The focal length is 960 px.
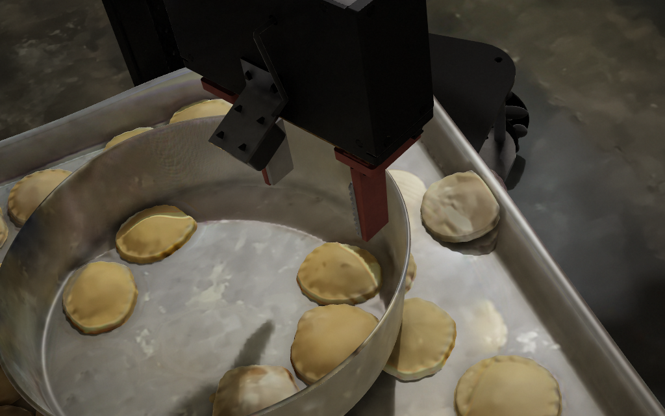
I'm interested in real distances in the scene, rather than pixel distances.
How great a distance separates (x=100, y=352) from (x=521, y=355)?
25.6 centimetres

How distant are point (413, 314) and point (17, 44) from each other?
1913 millimetres

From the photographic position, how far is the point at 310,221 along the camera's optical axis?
646 millimetres

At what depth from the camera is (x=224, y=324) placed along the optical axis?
1.951 ft

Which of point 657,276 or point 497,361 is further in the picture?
point 657,276

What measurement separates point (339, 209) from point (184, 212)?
0.110 meters

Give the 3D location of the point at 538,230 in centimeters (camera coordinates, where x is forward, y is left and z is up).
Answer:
(167.1, -35.7, -3.9)

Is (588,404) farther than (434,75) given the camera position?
No

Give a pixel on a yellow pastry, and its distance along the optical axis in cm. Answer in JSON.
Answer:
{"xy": [316, 275], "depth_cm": 60.3}

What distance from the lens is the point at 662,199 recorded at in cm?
167.8

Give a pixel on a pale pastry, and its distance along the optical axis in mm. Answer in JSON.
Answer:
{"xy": [469, 199], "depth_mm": 631}

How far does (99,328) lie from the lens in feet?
1.975

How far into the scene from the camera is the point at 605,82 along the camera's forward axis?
189.6 cm

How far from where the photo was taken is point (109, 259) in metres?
0.647

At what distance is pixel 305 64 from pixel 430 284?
222 mm

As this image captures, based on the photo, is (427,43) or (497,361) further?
(497,361)

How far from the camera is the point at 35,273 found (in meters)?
0.612

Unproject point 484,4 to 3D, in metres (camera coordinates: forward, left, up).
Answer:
(2.117, -0.334, 0.447)

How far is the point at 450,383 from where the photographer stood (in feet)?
1.846
